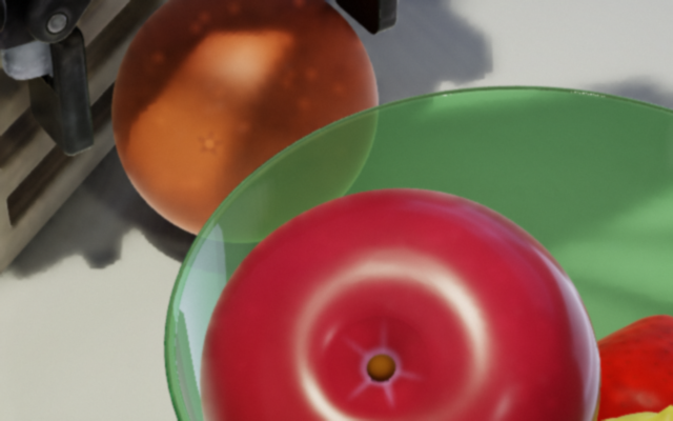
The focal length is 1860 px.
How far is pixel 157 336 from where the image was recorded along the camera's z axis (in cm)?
48.7

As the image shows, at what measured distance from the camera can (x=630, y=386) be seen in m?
0.41

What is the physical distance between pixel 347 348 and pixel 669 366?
11.2 cm

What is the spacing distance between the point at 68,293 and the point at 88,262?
0.01m

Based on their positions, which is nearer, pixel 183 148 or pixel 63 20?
pixel 63 20

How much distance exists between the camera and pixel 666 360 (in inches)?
16.37

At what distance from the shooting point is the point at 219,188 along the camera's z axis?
0.47 meters

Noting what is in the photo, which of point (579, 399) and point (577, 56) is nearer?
point (579, 399)

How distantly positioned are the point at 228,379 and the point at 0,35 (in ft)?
0.43

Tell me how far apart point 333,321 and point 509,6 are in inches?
11.07

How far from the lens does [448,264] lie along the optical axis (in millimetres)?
329

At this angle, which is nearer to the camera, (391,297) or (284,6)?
(391,297)

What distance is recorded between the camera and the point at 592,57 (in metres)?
0.57

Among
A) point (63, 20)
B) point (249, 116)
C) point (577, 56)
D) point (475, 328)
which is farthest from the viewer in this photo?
point (577, 56)

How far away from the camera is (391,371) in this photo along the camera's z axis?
32.9cm

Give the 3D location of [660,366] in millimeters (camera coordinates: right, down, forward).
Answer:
(72, 35, 414)

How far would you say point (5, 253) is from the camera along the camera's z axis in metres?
0.50

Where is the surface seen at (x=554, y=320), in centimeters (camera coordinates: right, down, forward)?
(3.9, 2.0, 33.0)

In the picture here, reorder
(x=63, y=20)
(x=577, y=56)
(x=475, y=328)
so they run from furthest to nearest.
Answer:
(x=577, y=56) → (x=63, y=20) → (x=475, y=328)

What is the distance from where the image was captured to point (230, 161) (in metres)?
0.47

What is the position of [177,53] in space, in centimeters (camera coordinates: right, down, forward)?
(-4.1, -4.0, 47.3)

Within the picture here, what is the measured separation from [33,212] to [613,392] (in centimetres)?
18.0

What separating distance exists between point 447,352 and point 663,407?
0.10 m
